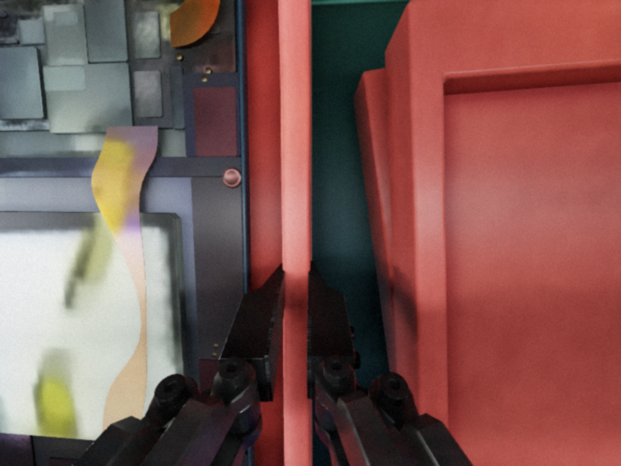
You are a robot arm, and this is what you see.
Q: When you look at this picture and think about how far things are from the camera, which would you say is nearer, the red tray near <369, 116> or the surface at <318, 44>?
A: red tray near <369, 116>
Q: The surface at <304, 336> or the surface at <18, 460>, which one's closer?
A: surface at <304, 336>
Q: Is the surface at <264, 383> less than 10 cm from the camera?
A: yes
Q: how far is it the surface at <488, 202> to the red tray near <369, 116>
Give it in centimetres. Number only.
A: 7
